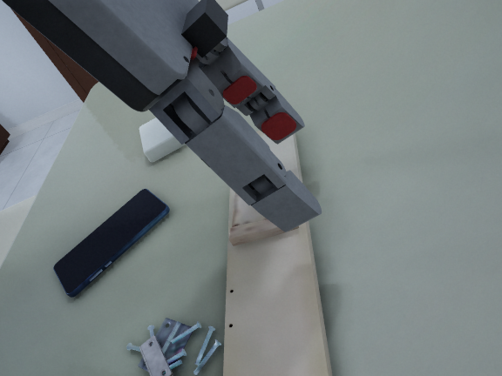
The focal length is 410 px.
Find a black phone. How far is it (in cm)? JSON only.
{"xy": [79, 270], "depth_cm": 50.0}
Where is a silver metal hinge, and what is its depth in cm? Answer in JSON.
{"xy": [155, 355], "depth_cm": 36.7}
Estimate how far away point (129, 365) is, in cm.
38.5
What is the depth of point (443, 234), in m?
0.344
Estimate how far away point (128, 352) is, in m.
0.396
